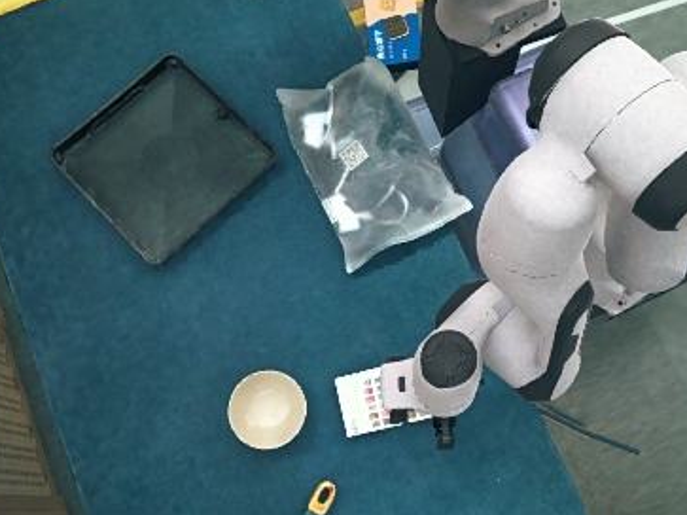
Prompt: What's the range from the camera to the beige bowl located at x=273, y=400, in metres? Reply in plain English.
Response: Seen from the camera, the beige bowl located at x=273, y=400 lies at a depth of 1.38 metres.

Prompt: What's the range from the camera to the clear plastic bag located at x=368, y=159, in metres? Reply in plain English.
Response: Seen from the camera, the clear plastic bag located at x=368, y=159 lies at a depth of 1.41 metres.

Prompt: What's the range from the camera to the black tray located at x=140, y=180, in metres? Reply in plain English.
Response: Seen from the camera, the black tray located at x=140, y=180 lies at a depth of 1.50 metres.

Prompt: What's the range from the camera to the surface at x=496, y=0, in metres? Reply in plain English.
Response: Seen from the camera, the surface at x=496, y=0 lies at a depth of 1.42 metres.

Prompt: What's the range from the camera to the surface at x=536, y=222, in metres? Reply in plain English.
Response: Seen from the camera, the surface at x=536, y=222 lies at a depth of 0.78 metres.

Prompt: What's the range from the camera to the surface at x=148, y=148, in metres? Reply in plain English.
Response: Seen from the camera, the surface at x=148, y=148 lies at a depth of 1.51 metres.

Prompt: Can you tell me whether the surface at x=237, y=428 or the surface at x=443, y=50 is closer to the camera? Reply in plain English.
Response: In the depth comparison of the surface at x=237, y=428 and the surface at x=443, y=50, the closer one is the surface at x=237, y=428.

